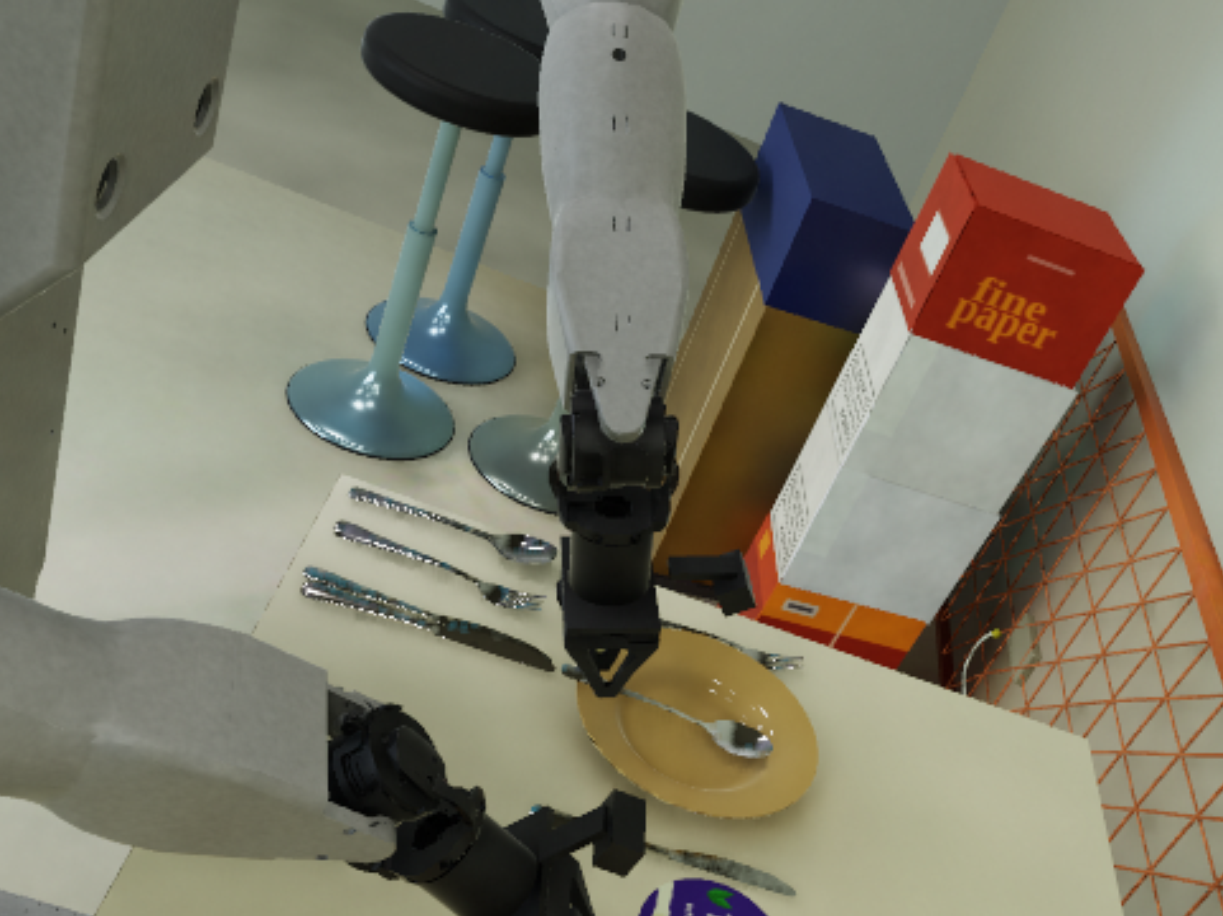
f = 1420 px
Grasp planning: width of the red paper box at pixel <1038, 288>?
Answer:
1.1 ft
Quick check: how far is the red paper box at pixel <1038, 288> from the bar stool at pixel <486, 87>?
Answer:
3.1 ft
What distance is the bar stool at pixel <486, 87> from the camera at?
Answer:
7.4 ft
